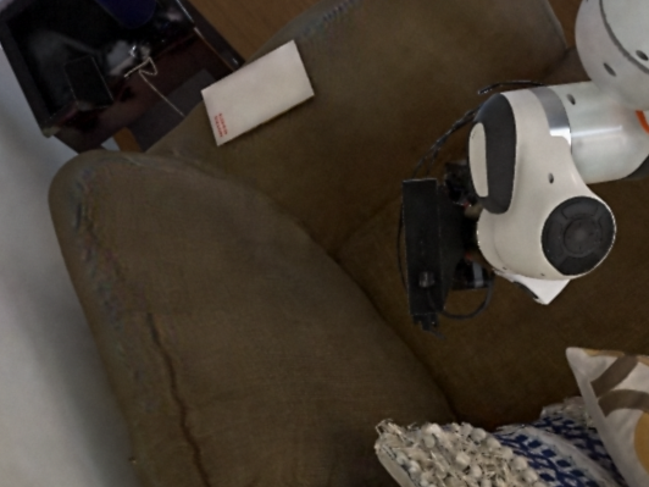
How far from the camera would you say the couch seen at (171, 309) is? Round it. Don't use digits.
=> one hundred thirty-seven centimetres
Point (171, 470) vs point (410, 83), which is nearer the lens?
=> point (171, 470)
So how far away from us is point (117, 280) in this picture? Round it. Don't use digits.
=> one hundred forty-one centimetres
Give the depth of point (120, 309) relative to the camera. Round it. Don't use digits.
=> one hundred thirty-nine centimetres
For this photo, is point (168, 446) or point (358, 169) closer to the camera?
=> point (168, 446)
Where along the depth axis is point (310, 209), counting from the camera? Round it. Don't use digits.
=> one hundred sixty-four centimetres
I need the actual distance from point (171, 470) to the couch seen at (171, 309), not the on-screen one. Round it. Don't use digits.
=> twenty-four centimetres
What's the 3D distance point (410, 83) to point (168, 446)? Round it. Don't use digits.
=> seventy-three centimetres
